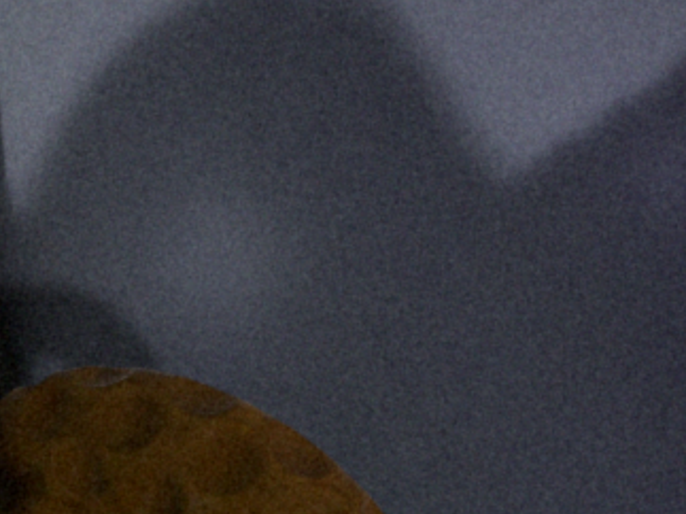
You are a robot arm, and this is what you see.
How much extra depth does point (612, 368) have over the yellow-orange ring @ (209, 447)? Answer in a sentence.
My estimate is 4.2 inches.
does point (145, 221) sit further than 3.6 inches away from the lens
yes
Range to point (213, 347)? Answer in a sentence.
Point (213, 347) sits about 7.3 inches away.
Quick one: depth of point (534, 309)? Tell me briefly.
7.1 inches or so.
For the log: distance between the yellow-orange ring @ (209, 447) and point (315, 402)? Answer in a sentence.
The distance is about 4.5 inches.
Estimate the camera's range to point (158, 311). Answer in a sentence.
That's 7.3 inches.
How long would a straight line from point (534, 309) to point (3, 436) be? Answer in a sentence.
I get 5.8 inches.
